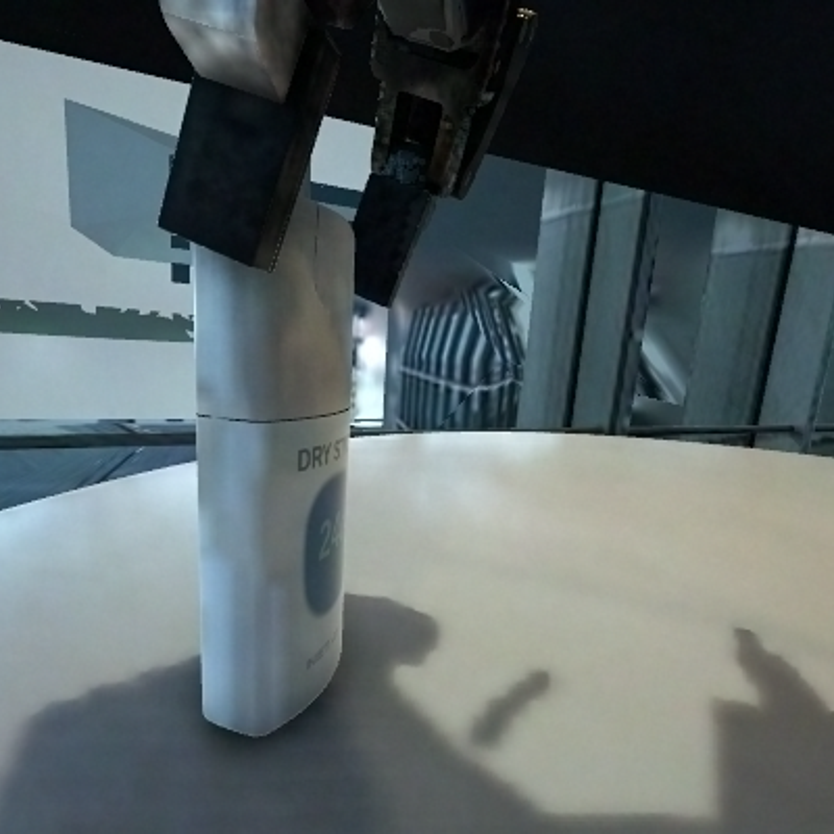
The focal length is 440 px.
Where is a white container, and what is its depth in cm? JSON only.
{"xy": [261, 497], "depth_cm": 9.1}
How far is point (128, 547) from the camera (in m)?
0.189
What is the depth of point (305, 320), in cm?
9.2
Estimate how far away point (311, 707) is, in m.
0.110
